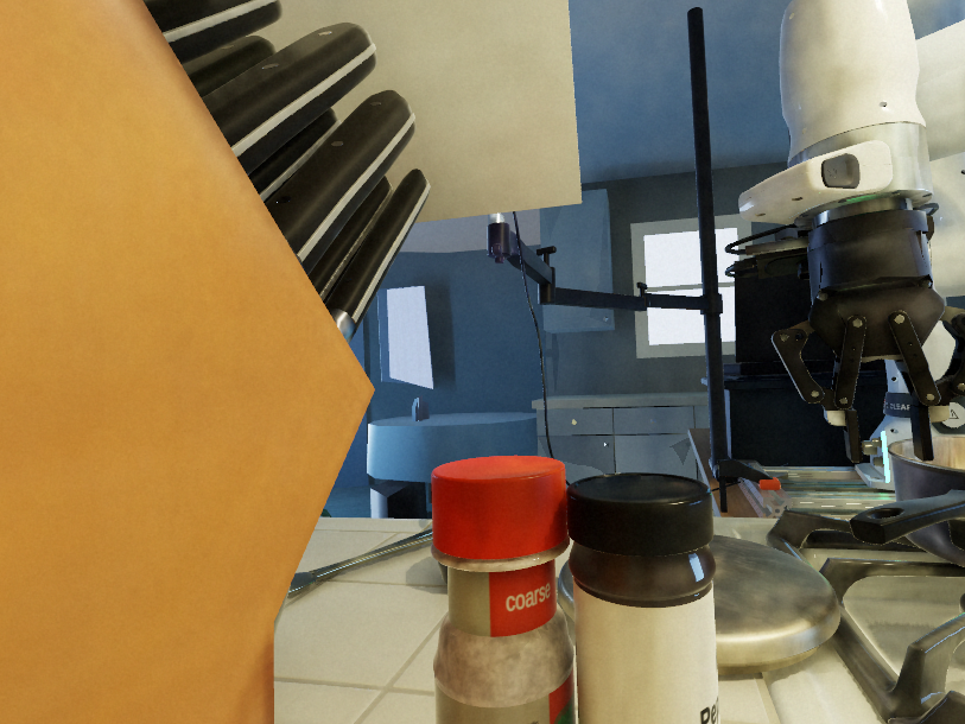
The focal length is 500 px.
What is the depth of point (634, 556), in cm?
13.3
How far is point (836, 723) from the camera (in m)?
0.21
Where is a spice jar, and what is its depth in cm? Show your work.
Pixel: (496, 665)
Edges: (433, 658), (574, 653)
Apparent span = √((574 − 433)² + (658 − 653)²) = 141 px
Physical span ≈ 4.3 cm
Depth = focal length × physical span / apparent span = 500 × 4.3 / 141 = 15.2 cm
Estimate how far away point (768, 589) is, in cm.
27.3
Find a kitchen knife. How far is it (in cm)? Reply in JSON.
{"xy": [262, 102], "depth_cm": 13.5}
